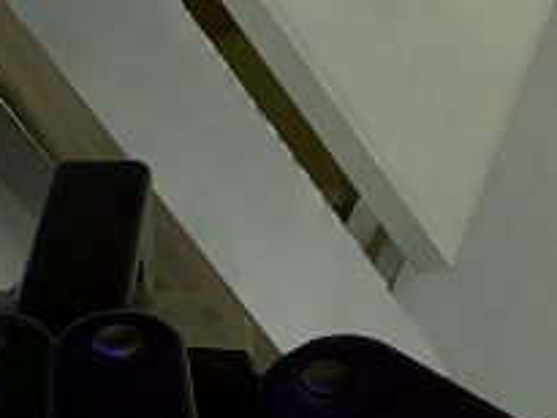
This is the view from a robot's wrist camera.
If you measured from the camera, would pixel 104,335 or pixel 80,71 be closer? pixel 104,335
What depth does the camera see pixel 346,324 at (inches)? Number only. 11.8
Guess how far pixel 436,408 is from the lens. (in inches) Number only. 4.5
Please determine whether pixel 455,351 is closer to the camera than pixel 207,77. no
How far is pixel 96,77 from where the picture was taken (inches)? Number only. 10.2
